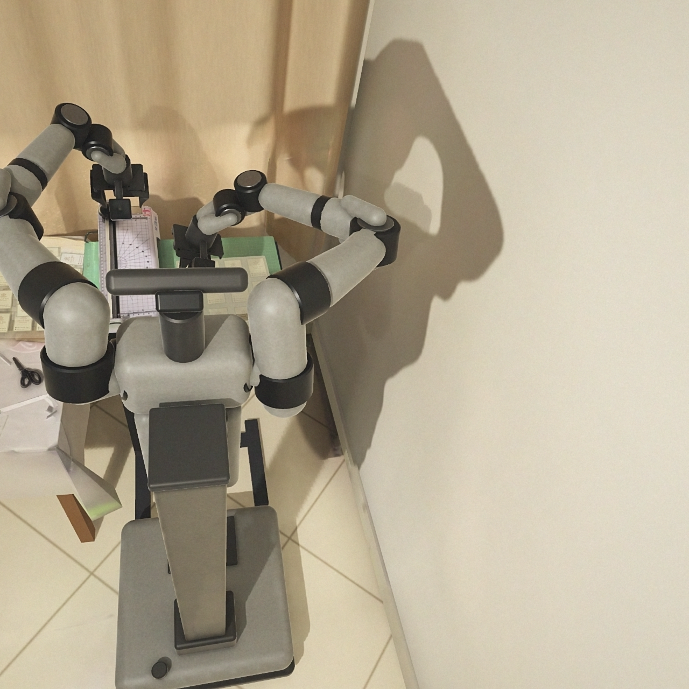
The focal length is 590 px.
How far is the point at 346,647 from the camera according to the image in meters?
1.842

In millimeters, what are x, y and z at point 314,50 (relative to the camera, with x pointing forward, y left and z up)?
(1526, 77, 762)

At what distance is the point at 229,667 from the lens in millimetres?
1584

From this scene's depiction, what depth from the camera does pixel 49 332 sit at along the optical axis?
77.2 centimetres

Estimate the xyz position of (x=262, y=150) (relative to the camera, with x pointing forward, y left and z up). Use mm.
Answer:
(1662, 230, 548)

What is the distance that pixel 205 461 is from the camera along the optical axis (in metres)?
0.829

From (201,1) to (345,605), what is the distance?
178.0 cm

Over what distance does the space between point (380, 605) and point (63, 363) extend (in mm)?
1492

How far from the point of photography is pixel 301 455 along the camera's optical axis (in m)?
2.226

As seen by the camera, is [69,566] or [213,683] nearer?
[213,683]

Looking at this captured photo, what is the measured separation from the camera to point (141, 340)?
2.816 ft

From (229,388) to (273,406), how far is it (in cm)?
7.6

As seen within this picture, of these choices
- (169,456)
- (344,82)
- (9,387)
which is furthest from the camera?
(344,82)

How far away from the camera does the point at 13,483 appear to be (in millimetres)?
1455

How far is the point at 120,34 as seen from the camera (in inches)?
53.56

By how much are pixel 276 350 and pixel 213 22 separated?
1.002 metres

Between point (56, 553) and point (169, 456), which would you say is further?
point (56, 553)
